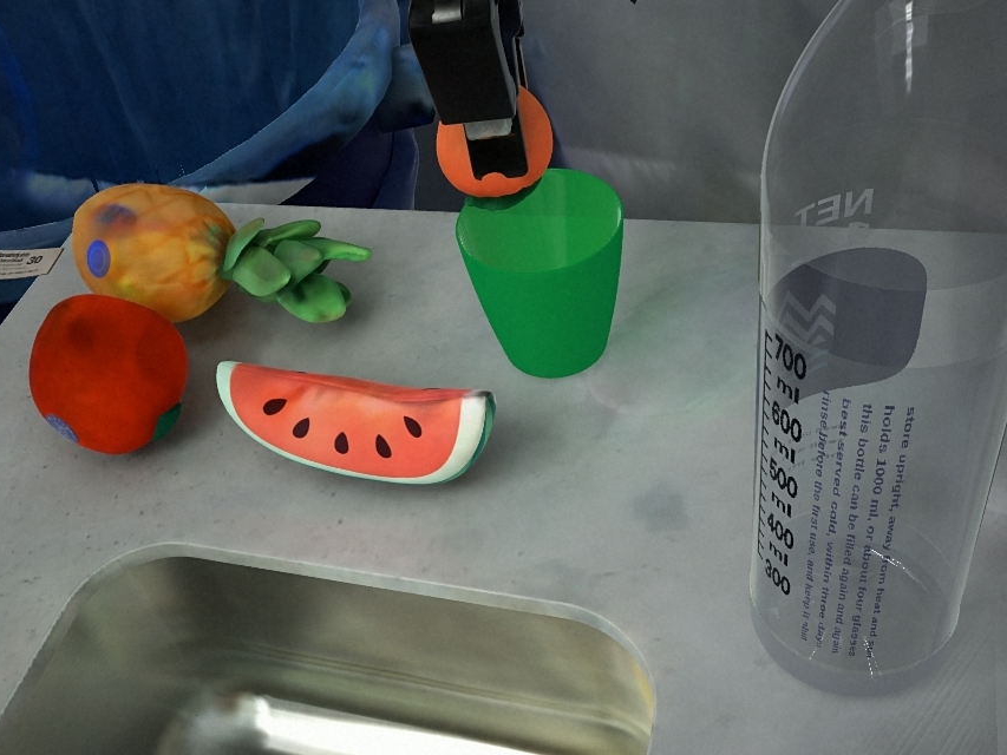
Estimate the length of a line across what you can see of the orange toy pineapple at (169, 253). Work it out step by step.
Physical size ≈ 15.4 cm
Opposite edges: (72, 230), (351, 297)
Size in the image = √((351 − 72)² + (297 − 230)²) = 287 px
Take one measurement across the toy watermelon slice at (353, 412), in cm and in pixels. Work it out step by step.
Physical size ≈ 4.5 cm
Opposite edges: (346, 475), (357, 378)
Size in the image = √((357 − 346)² + (475 − 378)²) = 98 px
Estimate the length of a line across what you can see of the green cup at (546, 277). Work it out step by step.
Physical size ≈ 7.0 cm
Opposite edges: (481, 306), (622, 245)
Size in the image = √((622 − 481)² + (306 − 245)²) = 154 px
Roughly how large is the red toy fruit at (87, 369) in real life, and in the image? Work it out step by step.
Physical size ≈ 7.8 cm
Opposite edges: (30, 355), (182, 393)
Size in the image = √((182 − 30)² + (393 − 355)²) = 157 px
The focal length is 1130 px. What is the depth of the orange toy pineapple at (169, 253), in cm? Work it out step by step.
Distance from the camera = focal length × physical size / size in the image = 1130 × 15.4 / 287 = 60.6 cm
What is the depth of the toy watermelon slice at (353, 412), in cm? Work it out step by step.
Distance from the camera = focal length × physical size / size in the image = 1130 × 4.5 / 98 = 51.9 cm
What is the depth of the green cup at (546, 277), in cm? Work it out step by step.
Distance from the camera = focal length × physical size / size in the image = 1130 × 7.0 / 154 = 51.4 cm
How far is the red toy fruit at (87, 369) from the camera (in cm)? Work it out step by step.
Distance from the camera = focal length × physical size / size in the image = 1130 × 7.8 / 157 = 56.1 cm
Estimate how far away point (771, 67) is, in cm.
79.7
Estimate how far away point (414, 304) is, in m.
0.61
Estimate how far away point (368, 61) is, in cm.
88.2
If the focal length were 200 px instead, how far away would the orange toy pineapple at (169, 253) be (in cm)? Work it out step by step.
Distance from the camera = focal length × physical size / size in the image = 200 × 15.4 / 287 = 10.7 cm
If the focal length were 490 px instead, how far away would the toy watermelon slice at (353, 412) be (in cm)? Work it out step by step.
Distance from the camera = focal length × physical size / size in the image = 490 × 4.5 / 98 = 22.5 cm
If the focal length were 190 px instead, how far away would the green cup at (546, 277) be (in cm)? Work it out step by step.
Distance from the camera = focal length × physical size / size in the image = 190 × 7.0 / 154 = 8.6 cm
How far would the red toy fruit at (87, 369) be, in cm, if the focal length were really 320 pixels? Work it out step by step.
Distance from the camera = focal length × physical size / size in the image = 320 × 7.8 / 157 = 15.9 cm
